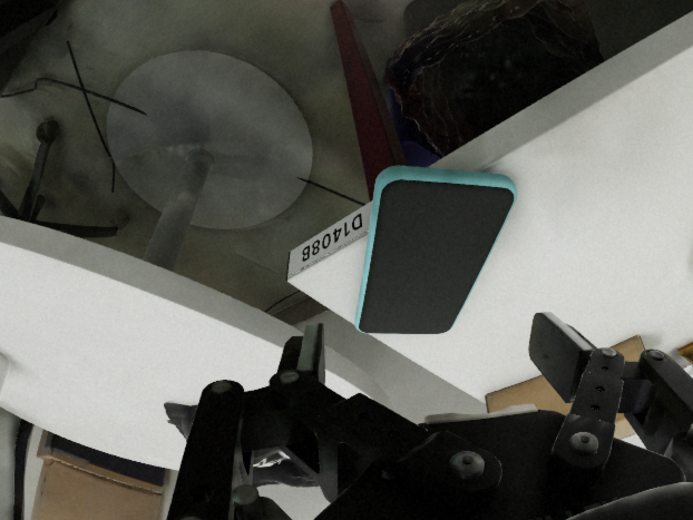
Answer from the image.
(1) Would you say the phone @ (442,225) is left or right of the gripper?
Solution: Right
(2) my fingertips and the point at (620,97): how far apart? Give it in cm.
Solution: 14.2 cm
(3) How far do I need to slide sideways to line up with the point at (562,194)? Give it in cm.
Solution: 8.3 cm right
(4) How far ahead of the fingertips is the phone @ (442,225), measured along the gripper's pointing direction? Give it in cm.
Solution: 4.1 cm
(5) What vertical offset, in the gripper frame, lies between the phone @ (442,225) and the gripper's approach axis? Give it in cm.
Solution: 3.7 cm up
